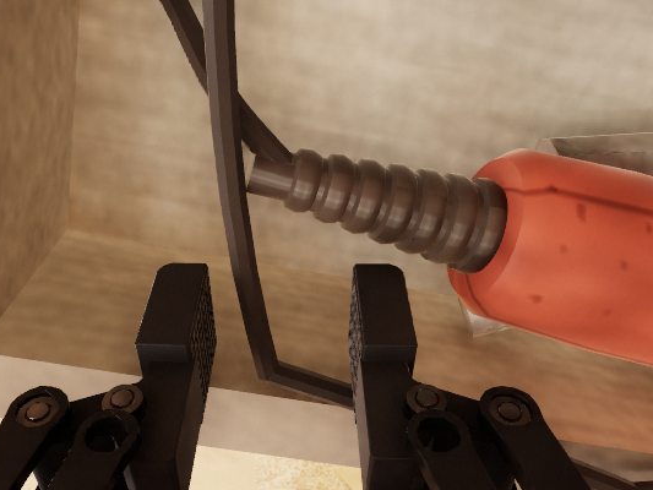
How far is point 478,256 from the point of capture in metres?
0.098

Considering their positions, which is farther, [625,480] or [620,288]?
[625,480]

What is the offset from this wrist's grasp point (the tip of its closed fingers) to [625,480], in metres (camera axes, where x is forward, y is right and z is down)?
(0.016, 0.064, 0.033)

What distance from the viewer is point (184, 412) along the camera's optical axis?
8.0 centimetres

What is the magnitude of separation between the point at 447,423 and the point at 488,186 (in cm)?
4.0

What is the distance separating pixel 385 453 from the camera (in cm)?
7.6

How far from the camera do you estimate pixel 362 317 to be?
0.090 metres

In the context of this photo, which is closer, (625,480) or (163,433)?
(163,433)

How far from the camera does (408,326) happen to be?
0.089 meters

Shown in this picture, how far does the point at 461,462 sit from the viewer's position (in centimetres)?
7.2

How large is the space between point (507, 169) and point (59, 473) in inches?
3.05

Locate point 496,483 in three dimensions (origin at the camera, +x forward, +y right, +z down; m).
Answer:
(0.083, 0.022, 0.031)

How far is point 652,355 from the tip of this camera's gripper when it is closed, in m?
0.062

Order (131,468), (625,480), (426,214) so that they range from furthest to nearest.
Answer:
(625,480) → (426,214) → (131,468)

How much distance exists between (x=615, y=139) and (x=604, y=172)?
1.29 inches

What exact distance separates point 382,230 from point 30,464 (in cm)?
5.8

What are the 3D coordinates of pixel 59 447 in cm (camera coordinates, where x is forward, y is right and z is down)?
(7.6, -3.3, 2.5)

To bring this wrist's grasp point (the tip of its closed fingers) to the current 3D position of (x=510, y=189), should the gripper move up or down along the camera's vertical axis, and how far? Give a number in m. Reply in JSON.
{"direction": "up", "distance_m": 0.021}

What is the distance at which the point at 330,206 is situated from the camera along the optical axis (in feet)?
0.308

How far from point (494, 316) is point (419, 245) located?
0.68 inches

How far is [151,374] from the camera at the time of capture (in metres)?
0.085

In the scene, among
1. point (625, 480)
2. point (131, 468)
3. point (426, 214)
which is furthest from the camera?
point (625, 480)

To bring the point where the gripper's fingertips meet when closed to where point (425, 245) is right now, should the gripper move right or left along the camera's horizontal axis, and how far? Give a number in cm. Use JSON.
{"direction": "right", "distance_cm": 2.3}

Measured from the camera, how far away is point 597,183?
9.7 centimetres

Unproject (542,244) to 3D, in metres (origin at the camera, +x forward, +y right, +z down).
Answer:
(0.092, 0.031, 0.000)

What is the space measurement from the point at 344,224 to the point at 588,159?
0.057 metres
